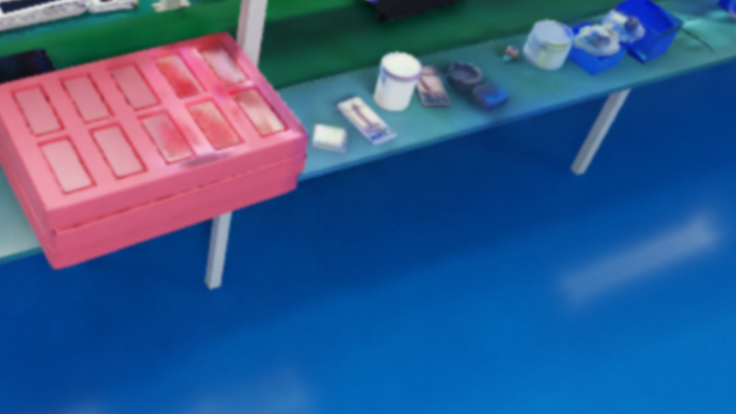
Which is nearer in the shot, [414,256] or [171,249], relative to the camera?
[171,249]

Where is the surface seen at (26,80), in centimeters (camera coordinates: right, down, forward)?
(-79.4, -29.5, 196.6)

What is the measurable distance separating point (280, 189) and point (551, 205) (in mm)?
1653

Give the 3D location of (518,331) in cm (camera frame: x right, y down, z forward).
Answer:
(48.5, 41.1, 309.0)

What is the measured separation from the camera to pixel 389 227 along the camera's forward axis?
3284 mm

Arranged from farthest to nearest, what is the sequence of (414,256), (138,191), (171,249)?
1. (414,256)
2. (171,249)
3. (138,191)

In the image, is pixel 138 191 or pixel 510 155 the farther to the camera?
pixel 510 155

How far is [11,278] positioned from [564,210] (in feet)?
6.739

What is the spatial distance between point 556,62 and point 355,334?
1.044 meters

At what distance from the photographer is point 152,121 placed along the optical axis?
1967mm

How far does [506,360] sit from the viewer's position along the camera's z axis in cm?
299.7

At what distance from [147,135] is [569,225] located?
6.541 feet

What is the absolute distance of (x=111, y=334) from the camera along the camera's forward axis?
2.710 metres

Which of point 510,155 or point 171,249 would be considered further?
point 510,155

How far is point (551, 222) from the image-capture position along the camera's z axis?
11.415ft

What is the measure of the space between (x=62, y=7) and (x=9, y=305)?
967mm

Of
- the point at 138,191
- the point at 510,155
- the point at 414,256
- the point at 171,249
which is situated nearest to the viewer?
the point at 138,191

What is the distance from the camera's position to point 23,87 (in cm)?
195.0

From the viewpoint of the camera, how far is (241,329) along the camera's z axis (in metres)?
2.837

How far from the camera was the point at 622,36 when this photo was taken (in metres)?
2.790

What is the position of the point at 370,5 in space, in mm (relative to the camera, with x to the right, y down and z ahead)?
(3, -630, 2807)

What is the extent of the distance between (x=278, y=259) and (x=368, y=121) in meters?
0.832

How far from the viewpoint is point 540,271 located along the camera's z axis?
329.6cm
